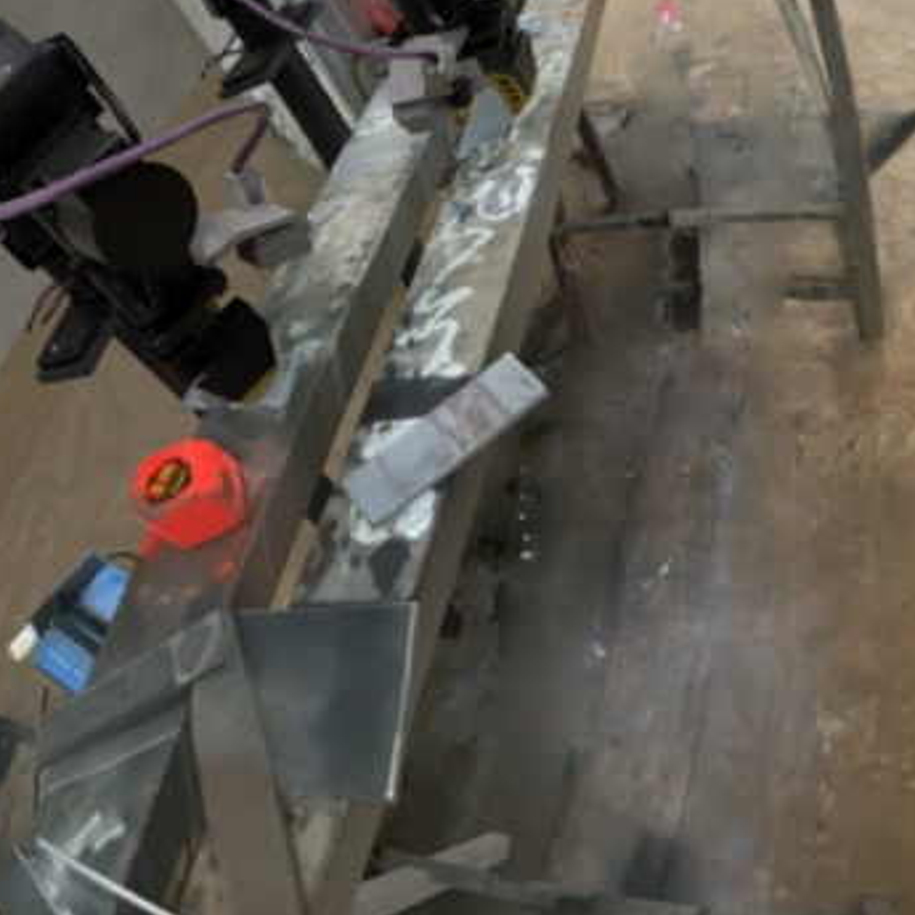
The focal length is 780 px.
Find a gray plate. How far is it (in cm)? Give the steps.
Location: (491, 415)
Edge pixels: (358, 506), (530, 372)
Apparent size = √((530 - 358)² + (506 - 372)²) = 218 px
Actual size ≈ 12.1 cm
Distance = focal length · actual size / apparent size = 780 · 12.1 / 218 = 43.3 cm
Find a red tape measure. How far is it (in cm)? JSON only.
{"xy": [184, 499], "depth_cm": 45.1}
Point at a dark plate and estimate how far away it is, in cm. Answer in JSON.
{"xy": [362, 682], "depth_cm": 36.9}
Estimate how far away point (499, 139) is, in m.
0.568
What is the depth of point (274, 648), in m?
0.405
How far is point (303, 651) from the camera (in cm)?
39.5
